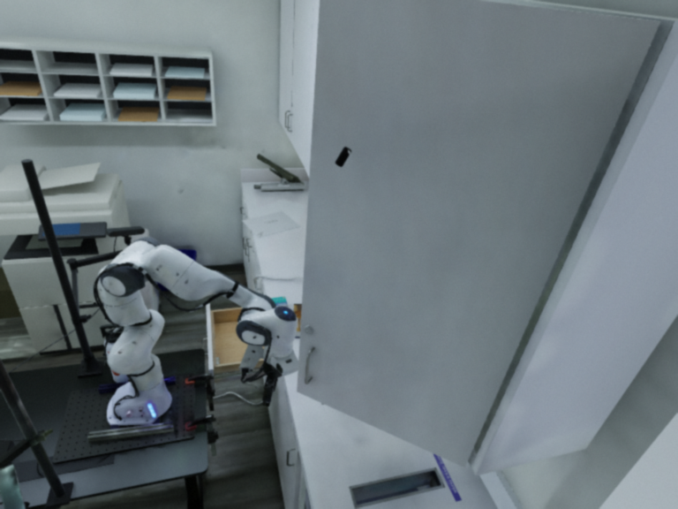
Looking through the camera, the white paper at x=259, y=223 is about 2788 millimeters away.
Of the cabinet door at x=288, y=88 and the surface at x=374, y=231, the one in front from the camera's view is the surface at x=374, y=231.
The camera sees the surface at x=342, y=251 at a depth of 844 millimeters.
The cabinet door at x=288, y=88 and the white paper at x=259, y=223 are 861 millimeters apart.
Measured from the camera, the closer of the surface at x=452, y=392 and the surface at x=268, y=433 is the surface at x=452, y=392.
The depth of the surface at x=128, y=460 is 1486 millimeters.
distance from the surface at x=531, y=322 to the surface at x=452, y=392 is roughly 238 millimeters
The camera is separated from the surface at x=474, y=220 by 701 millimeters.
